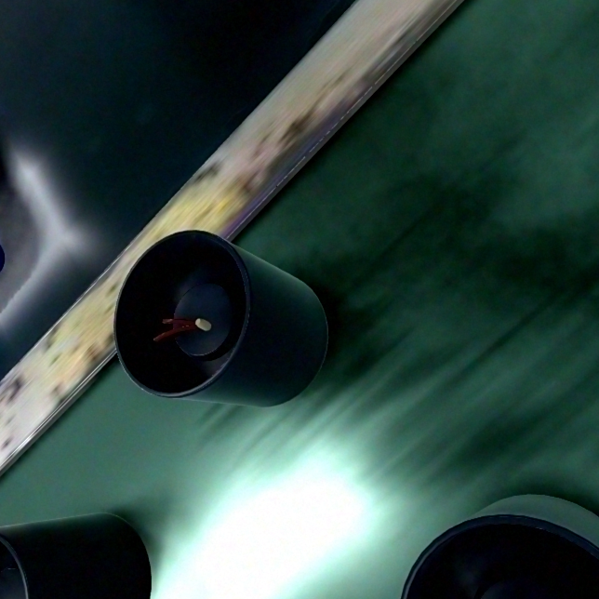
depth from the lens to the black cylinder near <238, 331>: 8.6 inches.
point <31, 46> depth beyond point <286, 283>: 6.8 inches.
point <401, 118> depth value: 10.4 inches.
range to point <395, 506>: 9.1 inches.
